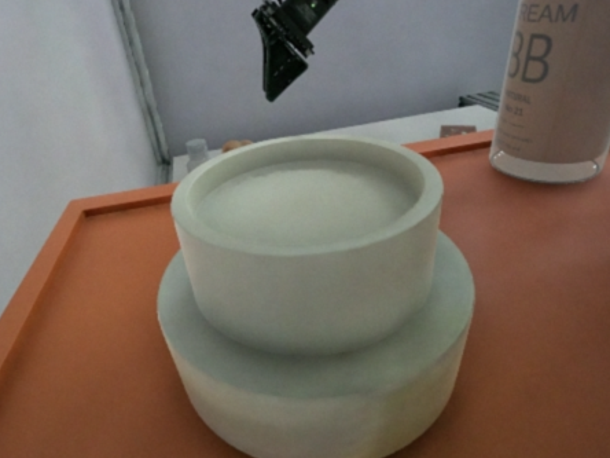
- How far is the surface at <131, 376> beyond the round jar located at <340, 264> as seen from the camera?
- 3.6 cm, approximately.
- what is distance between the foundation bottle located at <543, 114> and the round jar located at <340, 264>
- Somewhere around 12.2 cm.
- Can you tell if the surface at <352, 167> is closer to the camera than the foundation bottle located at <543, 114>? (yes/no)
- Yes
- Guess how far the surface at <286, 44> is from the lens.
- About 56.6 cm.
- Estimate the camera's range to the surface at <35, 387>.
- 8.6 cm, roughly.
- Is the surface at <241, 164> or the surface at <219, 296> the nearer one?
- That's the surface at <219, 296>.
